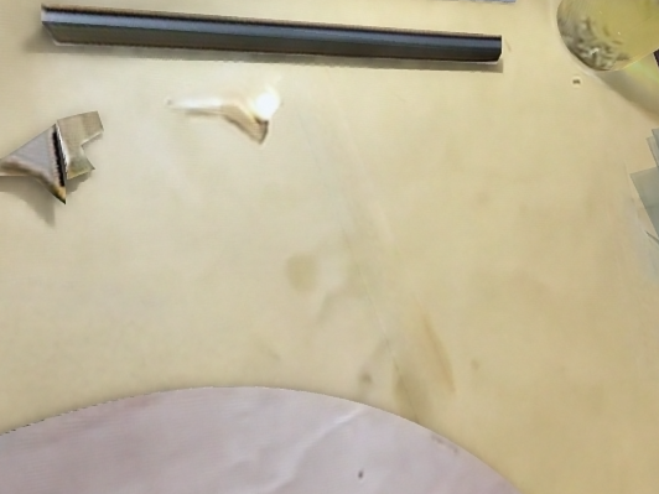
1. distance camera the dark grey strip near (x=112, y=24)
Roughly 29.4 cm from the viewpoint.
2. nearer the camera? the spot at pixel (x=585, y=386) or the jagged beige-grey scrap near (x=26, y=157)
The jagged beige-grey scrap near (x=26, y=157) is in front.
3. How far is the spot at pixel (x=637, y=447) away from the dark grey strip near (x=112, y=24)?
Around 47.0 cm, point to point.
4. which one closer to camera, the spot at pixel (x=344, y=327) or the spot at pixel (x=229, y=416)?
The spot at pixel (x=229, y=416) is nearer the lens.
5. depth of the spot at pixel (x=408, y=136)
Estimated at 41.2 cm.
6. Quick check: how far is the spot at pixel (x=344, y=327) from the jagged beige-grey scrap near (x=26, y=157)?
Roughly 21.6 cm.
